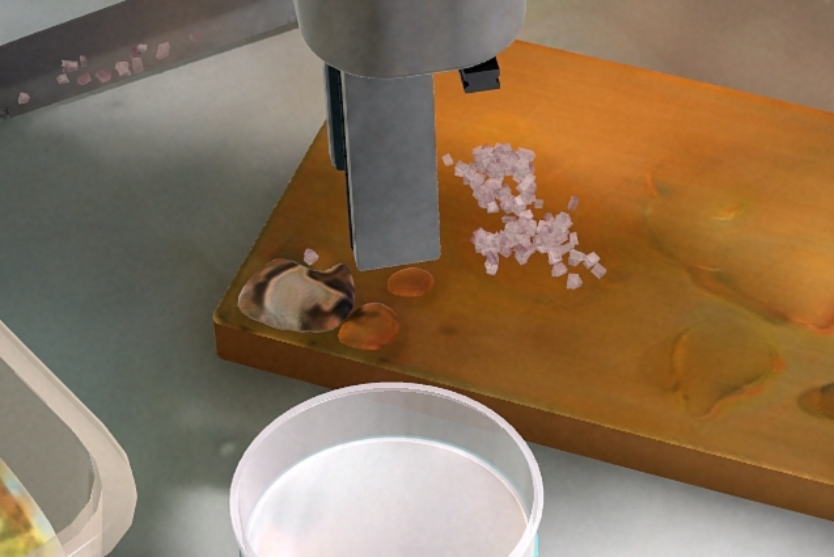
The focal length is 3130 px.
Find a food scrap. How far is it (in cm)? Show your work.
Position in the image: (305, 296)
Edges: (241, 291), (354, 300)
Apparent size = sqrt((354 - 241)^2 + (300 - 291)^2) = 113 px
True size: about 3.0 cm
Depth = focal length * true size / apparent size = 3130 * 3.0 / 113 = 83.1 cm
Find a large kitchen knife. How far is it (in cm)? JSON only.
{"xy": [110, 43], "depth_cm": 90.5}
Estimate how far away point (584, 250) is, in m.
0.826
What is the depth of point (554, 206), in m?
0.839
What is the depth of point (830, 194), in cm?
84.1
